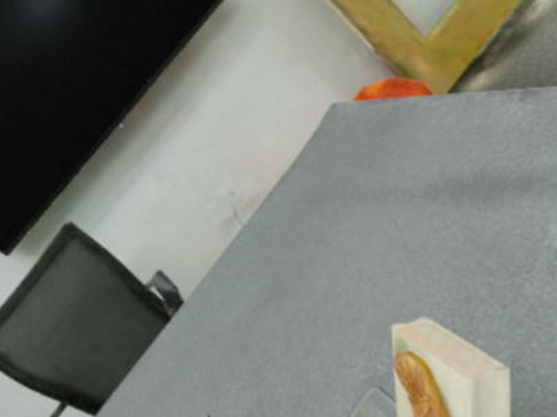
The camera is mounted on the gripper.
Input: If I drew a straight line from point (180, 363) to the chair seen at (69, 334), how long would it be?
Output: 91.5 cm
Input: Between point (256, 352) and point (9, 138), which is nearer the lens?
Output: point (256, 352)
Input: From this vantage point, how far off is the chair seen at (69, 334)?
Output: 143.8 cm
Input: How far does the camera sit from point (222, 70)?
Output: 196.9 cm
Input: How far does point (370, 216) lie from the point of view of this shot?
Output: 53.5 cm
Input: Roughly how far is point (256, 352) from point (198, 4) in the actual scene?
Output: 156.0 cm
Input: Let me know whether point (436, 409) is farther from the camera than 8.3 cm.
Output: yes
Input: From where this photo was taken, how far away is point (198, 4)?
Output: 177.6 cm
